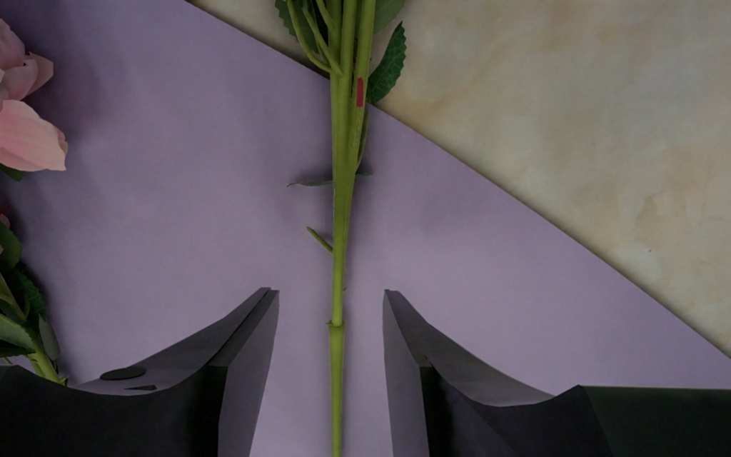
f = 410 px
What's the camera depth reading for the surface at [622, 450]?

0.030 m

How long would a straight line from the surface at [622, 450] to the surface at [258, 255] be?

0.161 m

Depth of the surface at [319, 384] from the viewer?

0.213 m

Measure the surface at [416, 43] to the surface at [96, 308], straight line.

0.186 m

